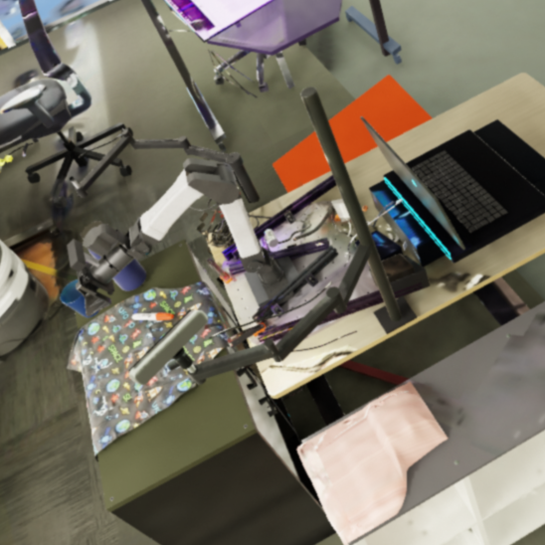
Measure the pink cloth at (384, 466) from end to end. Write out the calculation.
Actual span ≈ 33.4 cm
Endpoints: (322, 505), (443, 431)
Span in pixels = √((443 − 322)² + (505 − 431)²) = 142 px
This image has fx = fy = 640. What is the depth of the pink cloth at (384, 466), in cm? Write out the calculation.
Depth = focal length × actual span / span in pixels = 640 × 33.4 / 142 = 150.5 cm
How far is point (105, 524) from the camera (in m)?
2.328
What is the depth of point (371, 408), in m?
1.578
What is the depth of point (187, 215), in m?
3.372
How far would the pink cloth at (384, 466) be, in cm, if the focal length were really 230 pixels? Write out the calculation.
Depth = focal length × actual span / span in pixels = 230 × 33.4 / 142 = 54.1 cm
